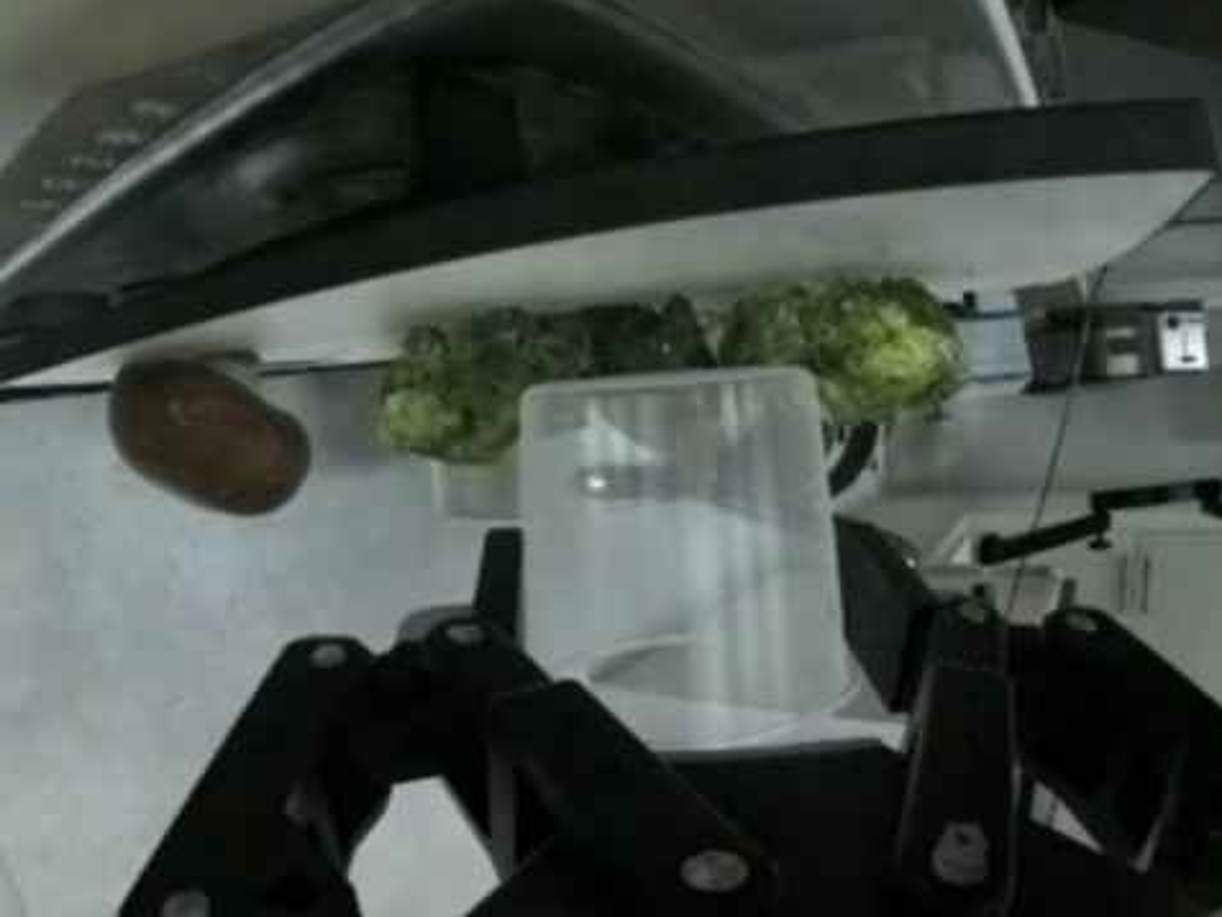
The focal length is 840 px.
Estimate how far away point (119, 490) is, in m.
0.607
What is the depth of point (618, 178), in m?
0.117
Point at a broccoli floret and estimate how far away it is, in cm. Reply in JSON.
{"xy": [439, 398], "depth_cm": 20.4}
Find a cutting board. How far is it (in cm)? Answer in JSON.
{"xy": [831, 190], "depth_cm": 10.3}
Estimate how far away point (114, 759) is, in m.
0.587
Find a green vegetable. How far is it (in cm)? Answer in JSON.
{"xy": [920, 349], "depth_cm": 17.5}
